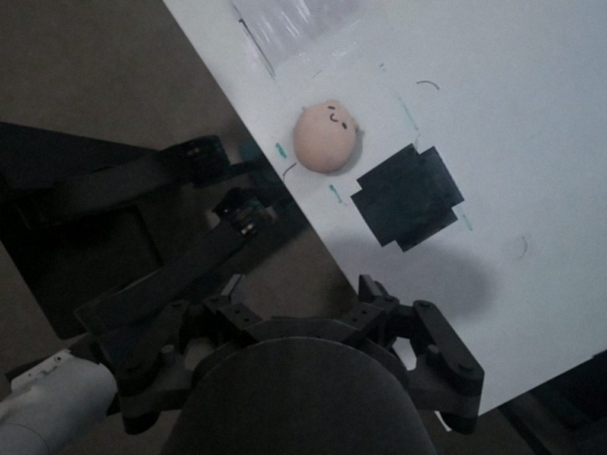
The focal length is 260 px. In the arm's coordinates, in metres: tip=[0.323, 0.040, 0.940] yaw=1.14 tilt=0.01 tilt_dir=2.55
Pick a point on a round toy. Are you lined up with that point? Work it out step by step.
Round toy: at (335, 134)
Spot straight below the gripper: (302, 195)
Gap right in the picture ≈ 0.044 m
Gap up in the picture ≈ 0.135 m
Picture right, in the arm's axes = (cos(yaw), sin(yaw)) = (cos(1.14), sin(1.14)) = (0.418, 0.909)
Picture up, in the arm's axes = (-sin(yaw), cos(yaw)) = (-0.909, 0.418)
Move = gap right × picture right + gap up × picture up = 0.044 × (0.418, 0.909) + 0.135 × (-0.909, 0.418) = (-0.104, 0.096) m
New position = tip + move = (0.323, 0.040) + (-0.104, 0.096) = (0.219, 0.136) m
Length of the move = √((-0.104)² + 0.096²) = 0.142 m
Lined up (within 0.02 m)? 0.142 ≥ 0.02, so no
